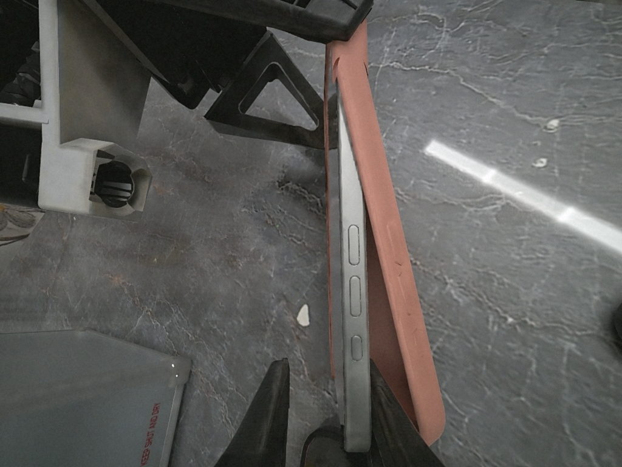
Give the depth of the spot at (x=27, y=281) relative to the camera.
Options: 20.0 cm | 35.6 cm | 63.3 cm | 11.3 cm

35.6 cm

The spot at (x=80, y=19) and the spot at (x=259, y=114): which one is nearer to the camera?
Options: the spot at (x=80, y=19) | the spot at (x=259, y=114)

the spot at (x=80, y=19)

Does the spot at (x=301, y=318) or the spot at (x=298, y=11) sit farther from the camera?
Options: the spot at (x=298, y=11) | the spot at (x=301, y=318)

the spot at (x=301, y=318)

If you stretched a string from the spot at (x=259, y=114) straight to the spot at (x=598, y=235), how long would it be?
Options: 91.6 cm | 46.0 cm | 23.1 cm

23.1 cm

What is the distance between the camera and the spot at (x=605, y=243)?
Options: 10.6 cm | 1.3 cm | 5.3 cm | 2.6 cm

10.6 cm

